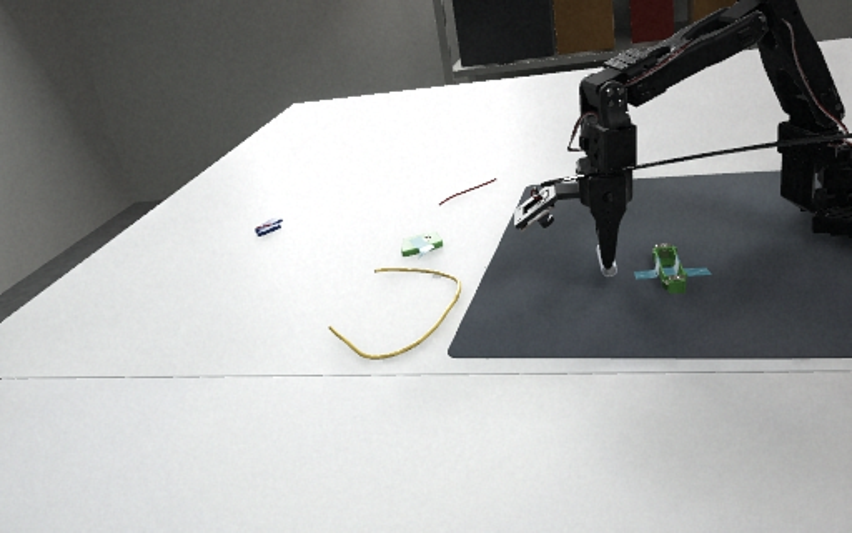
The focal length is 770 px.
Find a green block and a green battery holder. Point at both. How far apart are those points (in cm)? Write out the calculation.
Green block: at (420, 240), depth ≈ 89.7 cm
Green battery holder: at (666, 255), depth ≈ 76.2 cm
Difference across the image ≈ 24.6 cm
Depth difference = 89.7 - 76.2 = 13.5 cm
Straight-line distance = √(difference across the image² + depth difference²) = √(24.6² + 13.5²) = 28.1 cm
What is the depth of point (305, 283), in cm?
86.2
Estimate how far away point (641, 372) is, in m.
0.608
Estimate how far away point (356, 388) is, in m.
0.653
